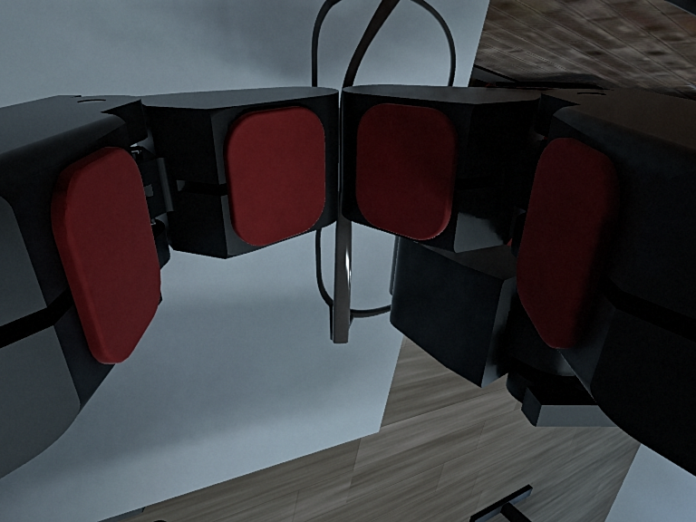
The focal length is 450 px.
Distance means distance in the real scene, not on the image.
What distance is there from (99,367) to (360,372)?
443 mm

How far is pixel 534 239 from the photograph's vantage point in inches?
3.50

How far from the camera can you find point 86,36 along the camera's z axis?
25.0 cm

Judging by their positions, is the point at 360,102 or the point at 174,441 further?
the point at 174,441

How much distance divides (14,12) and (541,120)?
271 millimetres

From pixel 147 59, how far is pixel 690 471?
0.311 m

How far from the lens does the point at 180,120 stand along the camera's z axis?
0.334 feet

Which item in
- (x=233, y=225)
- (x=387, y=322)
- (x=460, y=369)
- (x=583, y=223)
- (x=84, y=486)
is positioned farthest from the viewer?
(x=387, y=322)

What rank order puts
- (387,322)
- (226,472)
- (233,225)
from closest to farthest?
(233,225) → (226,472) → (387,322)

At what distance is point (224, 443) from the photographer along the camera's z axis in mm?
417

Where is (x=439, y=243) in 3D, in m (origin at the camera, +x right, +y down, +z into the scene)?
(0.024, -0.005, 0.122)

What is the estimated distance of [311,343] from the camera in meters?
0.439

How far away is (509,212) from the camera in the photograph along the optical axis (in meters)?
0.122

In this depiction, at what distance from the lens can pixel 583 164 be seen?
0.071m

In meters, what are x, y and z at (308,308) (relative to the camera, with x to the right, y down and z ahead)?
(-0.038, 0.045, 0.421)

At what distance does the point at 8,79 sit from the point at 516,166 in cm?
26.9

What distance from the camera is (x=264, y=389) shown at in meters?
0.423

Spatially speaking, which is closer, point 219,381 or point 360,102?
point 360,102

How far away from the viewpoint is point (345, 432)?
520 mm

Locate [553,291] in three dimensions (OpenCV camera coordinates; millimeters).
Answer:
(36, 5, 80)

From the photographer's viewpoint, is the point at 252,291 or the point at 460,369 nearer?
the point at 460,369

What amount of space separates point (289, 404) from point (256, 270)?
159 millimetres

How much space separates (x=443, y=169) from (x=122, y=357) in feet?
0.267
